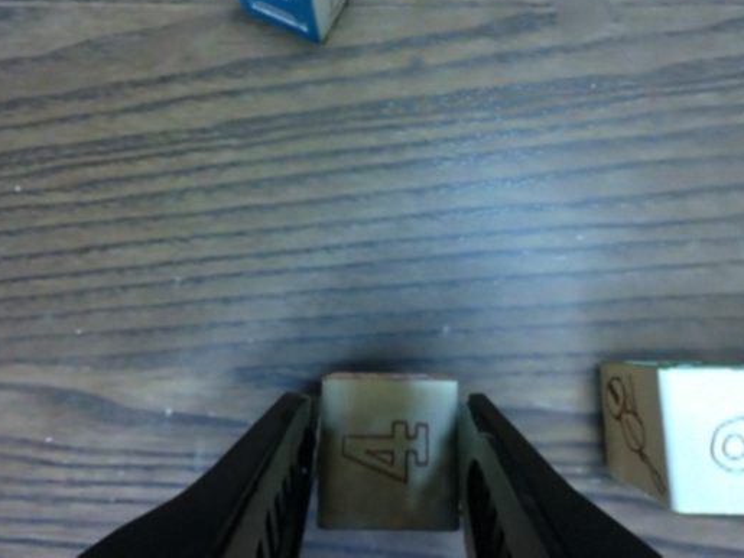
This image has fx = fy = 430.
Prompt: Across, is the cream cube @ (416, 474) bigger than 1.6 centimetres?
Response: Yes.

